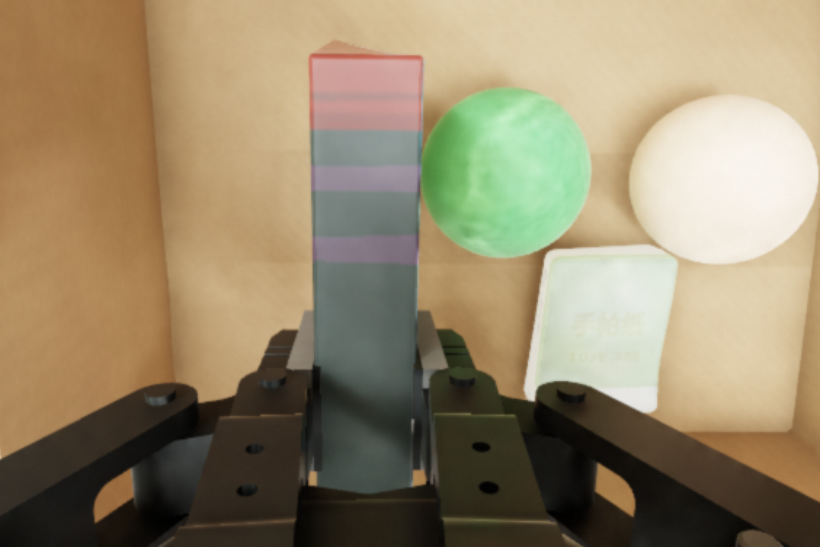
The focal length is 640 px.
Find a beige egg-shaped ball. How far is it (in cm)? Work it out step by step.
Location: (702, 189)
Edge pixels: (724, 94), (724, 262)
Apparent size = 262 - 94 = 168 px
True size ≈ 6.0 cm
Depth = focal length × true size / apparent size = 640 × 6.0 / 168 = 22.9 cm
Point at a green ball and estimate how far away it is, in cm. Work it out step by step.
Location: (496, 178)
Edge pixels: (505, 87), (505, 257)
Apparent size = 257 - 87 = 170 px
True size ≈ 5.9 cm
Depth = focal length × true size / apparent size = 640 × 5.9 / 170 = 22.2 cm
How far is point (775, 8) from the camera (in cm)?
25.7
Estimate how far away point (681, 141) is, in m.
0.224
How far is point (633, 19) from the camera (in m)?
0.257
